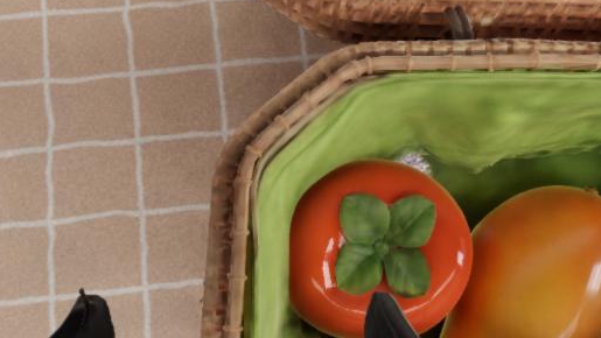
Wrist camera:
<question>Does pixel (186, 96) lie farther from the camera than the persimmon @ (371, 213)? (Y/N)</question>
<answer>Y</answer>
<question>Say whether pixel (425, 131) is located less than 40 cm from the camera that shot this. (Y/N)</question>
<answer>Y</answer>
<question>Where along the depth axis is pixel (123, 211), counting from the camera? [centimeters] Reply in plain English.</question>
<answer>Pixel (123, 211) sits about 32.2 cm away.</answer>
<question>Pixel (123, 211) is how far from the persimmon @ (371, 213)? [centimeters] Reply in plain English.</question>
<answer>It's about 13.7 cm.</answer>
